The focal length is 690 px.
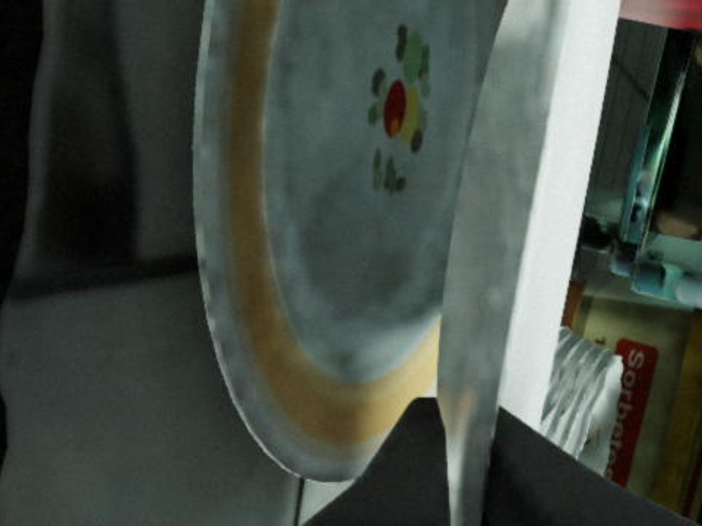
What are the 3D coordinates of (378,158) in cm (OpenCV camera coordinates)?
(0.7, -2.9, 18.8)

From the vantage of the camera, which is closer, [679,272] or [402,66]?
[402,66]

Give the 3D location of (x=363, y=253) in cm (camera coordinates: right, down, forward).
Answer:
(0.4, -0.3, 19.4)

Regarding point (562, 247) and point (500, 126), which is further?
point (562, 247)

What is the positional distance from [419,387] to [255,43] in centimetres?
14.0

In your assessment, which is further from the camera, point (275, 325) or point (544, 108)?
point (275, 325)

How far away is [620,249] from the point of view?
0.464 metres

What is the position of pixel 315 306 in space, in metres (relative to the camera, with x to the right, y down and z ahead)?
(-0.009, 0.011, 0.174)

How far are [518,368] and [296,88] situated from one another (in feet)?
0.337

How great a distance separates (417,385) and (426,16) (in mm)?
113

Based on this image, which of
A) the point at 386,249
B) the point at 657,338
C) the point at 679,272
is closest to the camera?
the point at 386,249

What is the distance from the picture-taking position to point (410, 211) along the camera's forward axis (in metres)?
0.216

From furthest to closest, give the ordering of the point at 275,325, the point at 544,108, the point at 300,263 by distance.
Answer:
the point at 300,263, the point at 275,325, the point at 544,108

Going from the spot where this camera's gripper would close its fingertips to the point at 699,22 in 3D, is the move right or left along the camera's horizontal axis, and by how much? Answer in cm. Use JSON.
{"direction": "right", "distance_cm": 17.3}

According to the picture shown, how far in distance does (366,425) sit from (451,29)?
12.3cm

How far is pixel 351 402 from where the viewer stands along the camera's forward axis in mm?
182

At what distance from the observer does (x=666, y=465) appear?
48.3cm

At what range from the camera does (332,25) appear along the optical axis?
15.4 cm

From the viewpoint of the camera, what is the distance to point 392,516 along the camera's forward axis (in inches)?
1.91

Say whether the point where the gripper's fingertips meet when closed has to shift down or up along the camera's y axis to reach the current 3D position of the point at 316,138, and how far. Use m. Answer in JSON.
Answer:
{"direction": "up", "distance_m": 0.052}

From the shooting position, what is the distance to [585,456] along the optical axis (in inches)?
14.79

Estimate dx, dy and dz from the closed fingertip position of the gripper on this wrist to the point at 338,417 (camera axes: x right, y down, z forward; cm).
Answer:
(-1.7, 1.5, 8.2)

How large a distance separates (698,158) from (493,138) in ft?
1.406

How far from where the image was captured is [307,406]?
0.518 ft

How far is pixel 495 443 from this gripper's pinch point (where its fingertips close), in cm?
2.7

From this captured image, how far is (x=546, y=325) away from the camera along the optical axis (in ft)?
0.693

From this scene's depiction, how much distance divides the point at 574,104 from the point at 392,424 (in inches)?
4.27
